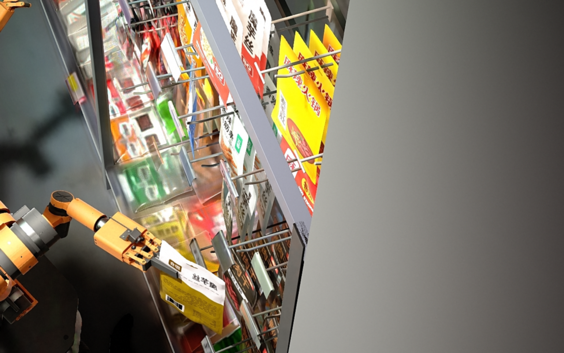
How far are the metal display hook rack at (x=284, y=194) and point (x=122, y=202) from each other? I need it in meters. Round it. 2.0 metres
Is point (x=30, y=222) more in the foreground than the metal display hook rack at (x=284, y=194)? no
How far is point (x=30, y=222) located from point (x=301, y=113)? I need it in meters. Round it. 0.5 metres
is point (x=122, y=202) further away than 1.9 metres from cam yes
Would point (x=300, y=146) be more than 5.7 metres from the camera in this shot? no
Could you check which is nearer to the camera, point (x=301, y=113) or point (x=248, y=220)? point (x=301, y=113)
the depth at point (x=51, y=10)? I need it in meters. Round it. 4.3 metres
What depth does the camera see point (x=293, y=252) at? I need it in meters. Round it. 2.0 metres
